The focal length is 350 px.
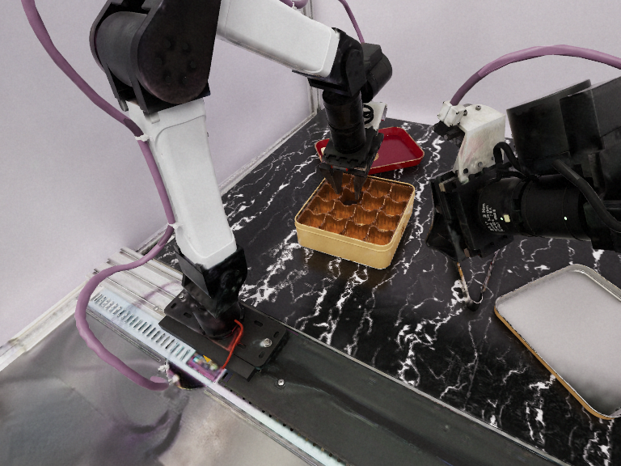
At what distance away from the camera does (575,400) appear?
0.430 m

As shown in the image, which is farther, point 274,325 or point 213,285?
point 274,325

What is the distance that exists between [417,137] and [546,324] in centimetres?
56.2

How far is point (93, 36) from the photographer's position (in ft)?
0.983

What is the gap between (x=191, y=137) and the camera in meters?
0.338

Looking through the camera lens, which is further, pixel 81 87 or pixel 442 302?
pixel 442 302

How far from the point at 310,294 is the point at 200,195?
0.277 meters

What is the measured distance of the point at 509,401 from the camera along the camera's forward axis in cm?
43.6

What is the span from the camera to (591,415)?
0.417 m

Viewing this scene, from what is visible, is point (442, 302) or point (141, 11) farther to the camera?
point (442, 302)

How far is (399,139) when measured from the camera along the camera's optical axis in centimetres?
90.7

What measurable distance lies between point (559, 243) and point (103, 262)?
0.847 m

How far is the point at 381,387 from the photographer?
1.507 feet

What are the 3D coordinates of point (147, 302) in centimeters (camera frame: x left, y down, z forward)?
(28.5, 12.1, 60.8)

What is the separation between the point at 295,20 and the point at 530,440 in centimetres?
54.3

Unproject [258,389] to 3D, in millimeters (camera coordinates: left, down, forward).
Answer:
(70, 211, 469)

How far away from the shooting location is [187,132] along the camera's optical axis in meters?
0.331
